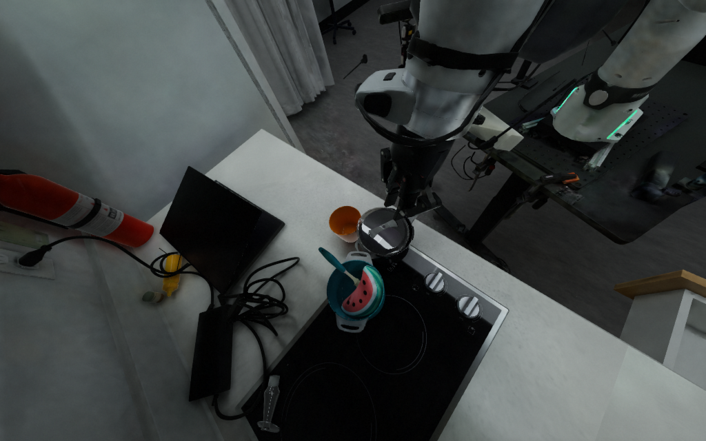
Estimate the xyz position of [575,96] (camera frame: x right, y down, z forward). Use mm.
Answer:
(618, -346, 570)

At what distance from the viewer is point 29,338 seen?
327 mm

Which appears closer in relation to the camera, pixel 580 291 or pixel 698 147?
pixel 698 147

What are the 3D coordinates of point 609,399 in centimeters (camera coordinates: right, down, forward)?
(40.8, 28.5, 32.7)

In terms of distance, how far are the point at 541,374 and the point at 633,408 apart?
117mm

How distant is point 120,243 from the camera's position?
0.651 metres

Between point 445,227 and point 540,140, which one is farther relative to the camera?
point 445,227

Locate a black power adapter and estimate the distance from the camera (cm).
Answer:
[212,377], 42.1 cm

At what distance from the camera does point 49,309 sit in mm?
382

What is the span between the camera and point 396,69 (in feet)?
0.781

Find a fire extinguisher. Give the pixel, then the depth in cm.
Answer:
(41, 193), 46.5 cm

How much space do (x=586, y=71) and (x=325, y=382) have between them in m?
1.371

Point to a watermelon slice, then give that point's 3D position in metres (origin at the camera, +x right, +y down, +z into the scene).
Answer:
(363,305), at (0.020, 0.161, 0.388)

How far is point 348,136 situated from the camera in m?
2.050

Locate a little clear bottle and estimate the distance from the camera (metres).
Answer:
(269, 402), 0.380 metres

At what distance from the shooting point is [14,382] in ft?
0.917

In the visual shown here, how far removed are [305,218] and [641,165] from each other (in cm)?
96.5

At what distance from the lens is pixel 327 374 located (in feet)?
1.331

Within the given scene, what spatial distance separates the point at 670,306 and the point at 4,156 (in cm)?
153.0

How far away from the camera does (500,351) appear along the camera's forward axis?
37.8 centimetres

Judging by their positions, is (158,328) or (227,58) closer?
(158,328)
